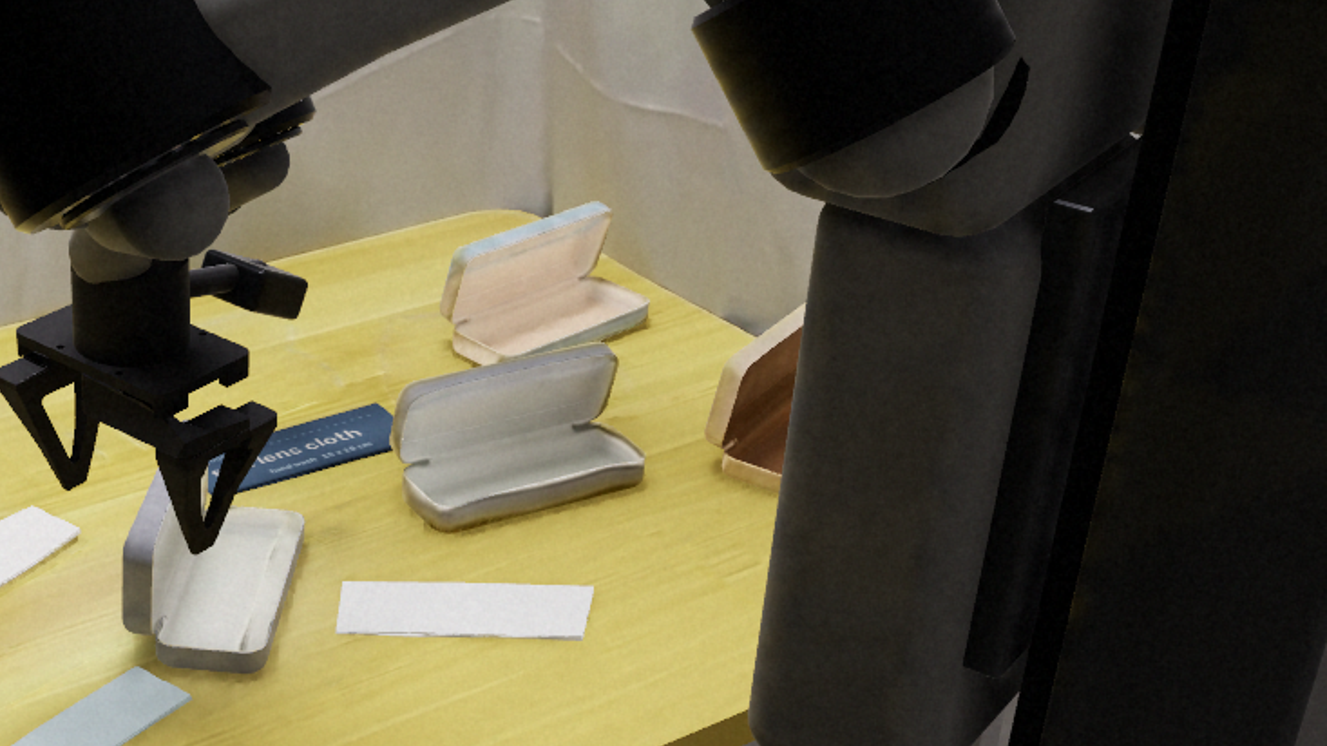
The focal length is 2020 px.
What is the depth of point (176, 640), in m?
1.153
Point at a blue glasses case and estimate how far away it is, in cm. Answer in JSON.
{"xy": [540, 312], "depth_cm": 154.6}
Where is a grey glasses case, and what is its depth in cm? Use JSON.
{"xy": [491, 431], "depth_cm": 133.3}
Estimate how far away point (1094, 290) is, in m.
0.798
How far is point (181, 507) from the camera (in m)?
0.973
